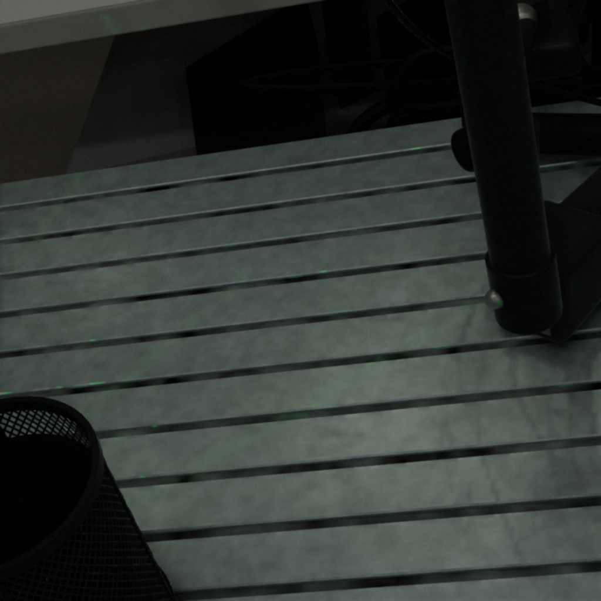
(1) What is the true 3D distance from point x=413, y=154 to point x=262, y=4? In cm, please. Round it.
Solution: 13
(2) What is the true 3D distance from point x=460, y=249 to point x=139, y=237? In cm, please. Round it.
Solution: 18
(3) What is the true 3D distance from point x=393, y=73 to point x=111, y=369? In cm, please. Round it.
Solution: 28
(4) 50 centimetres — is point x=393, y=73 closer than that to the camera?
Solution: No.
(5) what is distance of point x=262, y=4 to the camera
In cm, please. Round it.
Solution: 75
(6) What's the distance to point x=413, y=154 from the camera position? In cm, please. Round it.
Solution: 72
